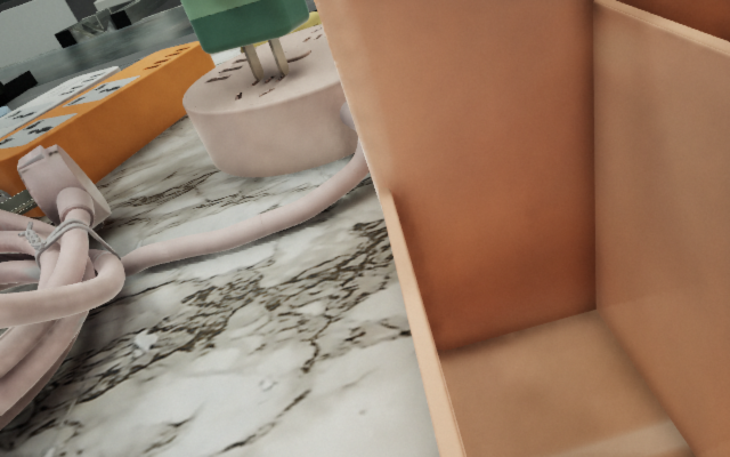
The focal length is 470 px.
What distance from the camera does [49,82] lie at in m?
0.577

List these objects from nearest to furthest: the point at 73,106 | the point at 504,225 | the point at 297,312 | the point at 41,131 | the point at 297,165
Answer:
1. the point at 504,225
2. the point at 297,312
3. the point at 297,165
4. the point at 41,131
5. the point at 73,106

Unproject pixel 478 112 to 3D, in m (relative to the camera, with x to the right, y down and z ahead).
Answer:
(0.016, -0.017, 0.067)

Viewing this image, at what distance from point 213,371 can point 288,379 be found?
0.021 metres

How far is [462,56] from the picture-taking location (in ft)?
0.205

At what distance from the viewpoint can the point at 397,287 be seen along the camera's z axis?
11.9 centimetres

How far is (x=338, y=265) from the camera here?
0.437 ft

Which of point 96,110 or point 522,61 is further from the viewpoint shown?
point 96,110

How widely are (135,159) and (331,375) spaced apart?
0.683 ft

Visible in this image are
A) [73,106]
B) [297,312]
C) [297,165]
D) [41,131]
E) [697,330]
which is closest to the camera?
[697,330]

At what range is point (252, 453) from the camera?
0.093 meters

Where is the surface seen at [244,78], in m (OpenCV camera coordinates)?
(-0.053, -0.066, 0.208)

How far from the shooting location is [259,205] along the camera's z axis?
176mm

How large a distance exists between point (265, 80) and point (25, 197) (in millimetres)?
100

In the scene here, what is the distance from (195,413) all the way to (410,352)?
5.0 cm

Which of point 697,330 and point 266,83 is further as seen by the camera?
point 266,83

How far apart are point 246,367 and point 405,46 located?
8.3 cm

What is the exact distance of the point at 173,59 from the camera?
29.1cm

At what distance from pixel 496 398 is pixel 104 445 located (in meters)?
0.086

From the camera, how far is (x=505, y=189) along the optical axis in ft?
0.247

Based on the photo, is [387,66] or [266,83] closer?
[387,66]

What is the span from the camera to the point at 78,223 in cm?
14.8

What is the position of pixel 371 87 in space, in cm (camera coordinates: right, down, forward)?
(0.1, -1.9, 6.4)
